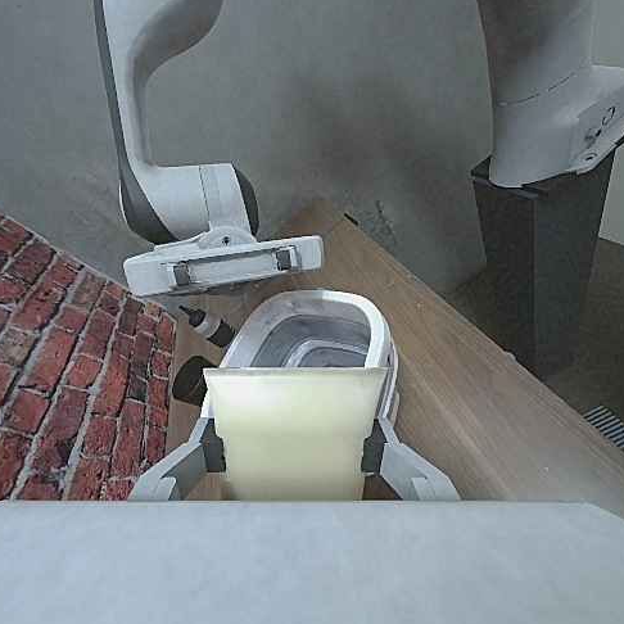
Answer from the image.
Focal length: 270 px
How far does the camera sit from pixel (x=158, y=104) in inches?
27.3 in.
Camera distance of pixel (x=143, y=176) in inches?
13.0 in.
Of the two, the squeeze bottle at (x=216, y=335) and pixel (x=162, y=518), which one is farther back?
The squeeze bottle at (x=216, y=335).
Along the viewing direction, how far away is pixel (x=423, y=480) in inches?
3.8 in.
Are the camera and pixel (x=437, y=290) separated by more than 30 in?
Yes.
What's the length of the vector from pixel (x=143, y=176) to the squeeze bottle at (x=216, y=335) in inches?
14.8 in.
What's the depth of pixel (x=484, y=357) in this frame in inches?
15.9 in.
